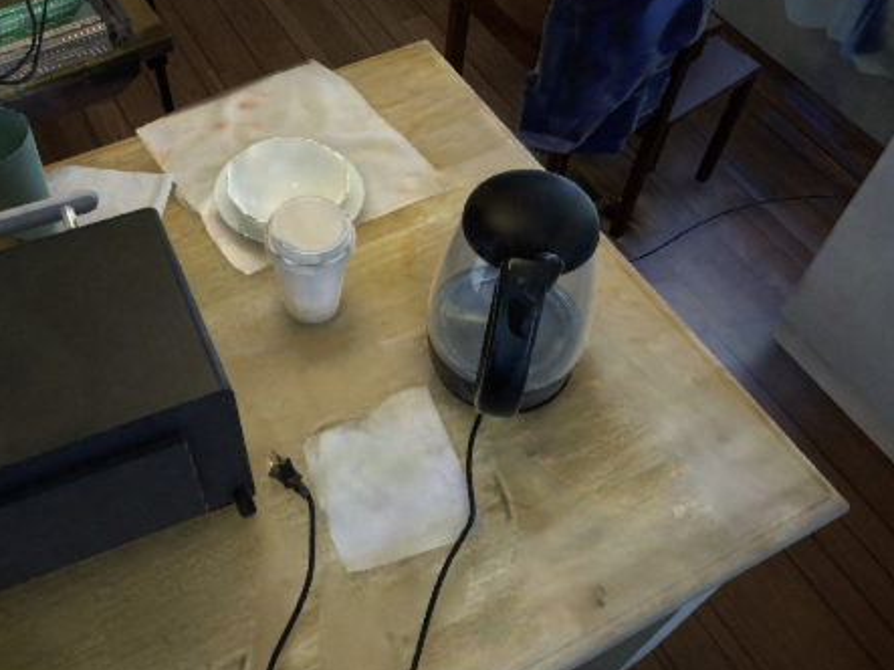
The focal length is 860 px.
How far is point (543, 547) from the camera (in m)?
0.78
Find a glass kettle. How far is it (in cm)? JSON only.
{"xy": [527, 331], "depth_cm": 68.2}
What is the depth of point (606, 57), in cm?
155.0
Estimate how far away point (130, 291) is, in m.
0.68
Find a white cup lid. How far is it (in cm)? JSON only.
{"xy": [309, 241], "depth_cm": 81.9}
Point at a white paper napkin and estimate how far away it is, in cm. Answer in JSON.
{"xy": [408, 461], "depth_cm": 82.8}
